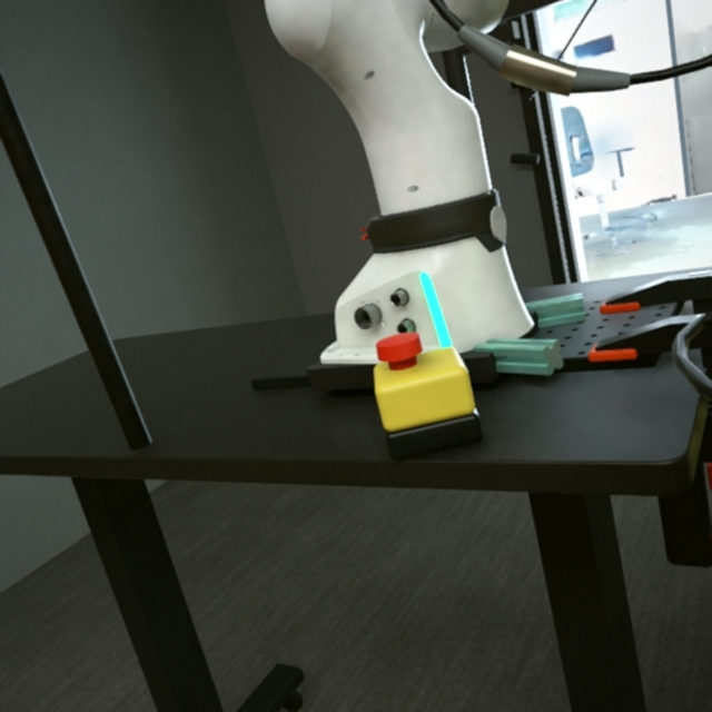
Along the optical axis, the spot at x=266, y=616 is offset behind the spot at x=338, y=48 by 135.1 centimetres.
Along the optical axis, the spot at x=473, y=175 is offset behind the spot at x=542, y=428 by 11.3 centimetres.
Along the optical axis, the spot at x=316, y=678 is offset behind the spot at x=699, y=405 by 114.2 centimetres.
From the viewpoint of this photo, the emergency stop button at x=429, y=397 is 55.2 centimetres away.
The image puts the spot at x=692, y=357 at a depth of 62.7 centimetres.
